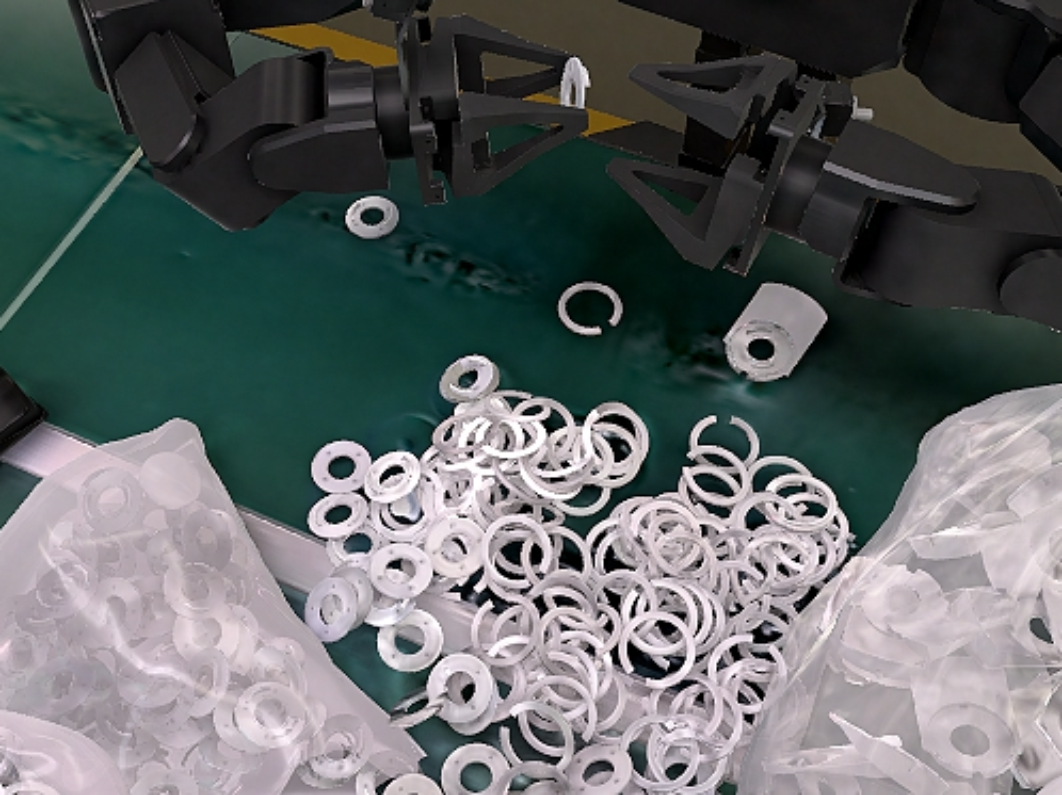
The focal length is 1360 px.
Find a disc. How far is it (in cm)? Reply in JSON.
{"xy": [395, 550], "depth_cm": 97.2}
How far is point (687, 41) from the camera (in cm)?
236.8
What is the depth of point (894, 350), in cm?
107.7
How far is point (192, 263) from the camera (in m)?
1.16
